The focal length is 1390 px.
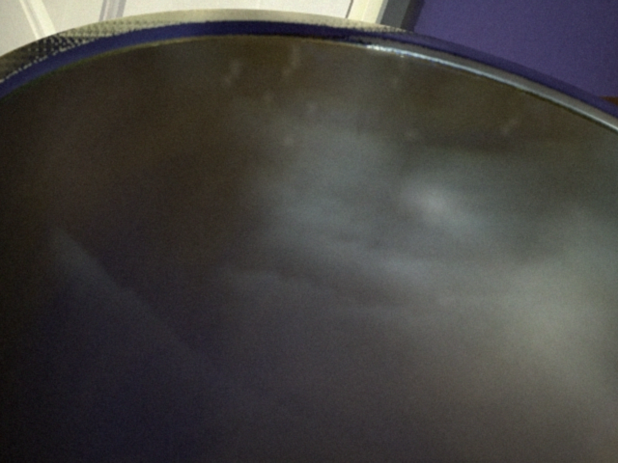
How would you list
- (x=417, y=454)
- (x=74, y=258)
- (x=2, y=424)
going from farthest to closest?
(x=417, y=454)
(x=74, y=258)
(x=2, y=424)

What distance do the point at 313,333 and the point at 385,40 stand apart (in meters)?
0.067

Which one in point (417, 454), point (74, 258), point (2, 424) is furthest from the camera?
point (417, 454)

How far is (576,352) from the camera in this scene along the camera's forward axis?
313 mm

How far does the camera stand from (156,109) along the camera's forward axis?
11.28 inches

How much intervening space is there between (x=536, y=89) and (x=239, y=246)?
74 millimetres

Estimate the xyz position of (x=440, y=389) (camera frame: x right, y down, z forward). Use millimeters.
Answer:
(30, 36, 315)

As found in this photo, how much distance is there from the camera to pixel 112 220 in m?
0.287

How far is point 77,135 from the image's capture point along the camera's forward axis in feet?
0.895

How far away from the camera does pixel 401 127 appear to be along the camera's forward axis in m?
0.312

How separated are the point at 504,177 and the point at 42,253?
4.19 inches

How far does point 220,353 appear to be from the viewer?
0.996 ft

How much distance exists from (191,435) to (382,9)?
56.1cm

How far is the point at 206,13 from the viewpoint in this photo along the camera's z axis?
28.7 cm

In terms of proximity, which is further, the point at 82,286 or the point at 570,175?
the point at 570,175

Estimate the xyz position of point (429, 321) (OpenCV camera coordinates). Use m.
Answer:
(0.028, 0.021, 0.319)

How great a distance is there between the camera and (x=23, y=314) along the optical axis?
268mm

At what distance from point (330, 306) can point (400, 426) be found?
3.1cm

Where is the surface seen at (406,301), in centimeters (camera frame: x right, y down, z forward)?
(2.2, 1.6, 31.9)

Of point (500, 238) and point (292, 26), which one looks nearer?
point (292, 26)

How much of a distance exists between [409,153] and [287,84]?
1.33 inches

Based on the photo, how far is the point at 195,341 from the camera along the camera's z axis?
0.987 feet
